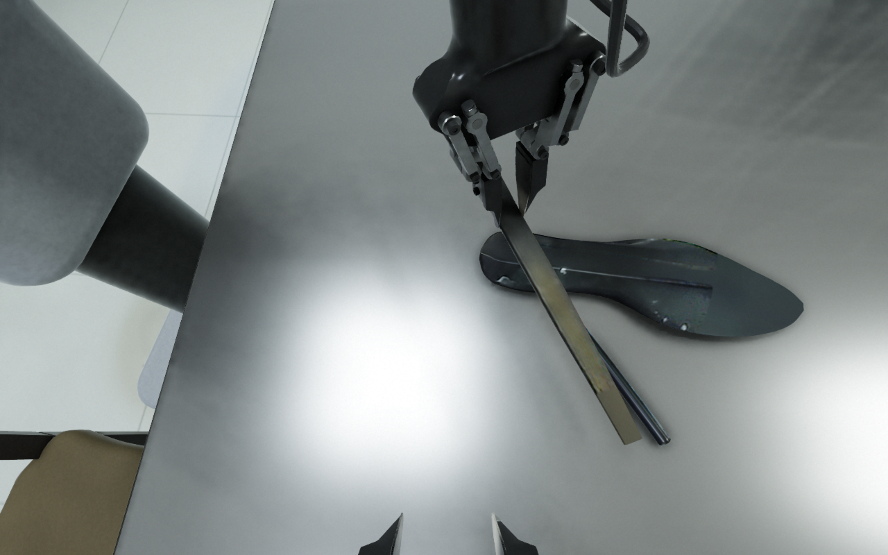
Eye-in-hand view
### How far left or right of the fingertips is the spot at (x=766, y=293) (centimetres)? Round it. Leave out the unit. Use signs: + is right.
+27

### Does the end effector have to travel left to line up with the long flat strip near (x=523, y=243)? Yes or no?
No

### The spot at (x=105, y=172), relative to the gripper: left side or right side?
left

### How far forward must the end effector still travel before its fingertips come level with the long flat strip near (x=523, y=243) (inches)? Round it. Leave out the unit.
4

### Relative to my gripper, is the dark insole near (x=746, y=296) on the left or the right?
right

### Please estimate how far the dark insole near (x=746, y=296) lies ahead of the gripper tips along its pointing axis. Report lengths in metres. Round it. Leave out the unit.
0.18

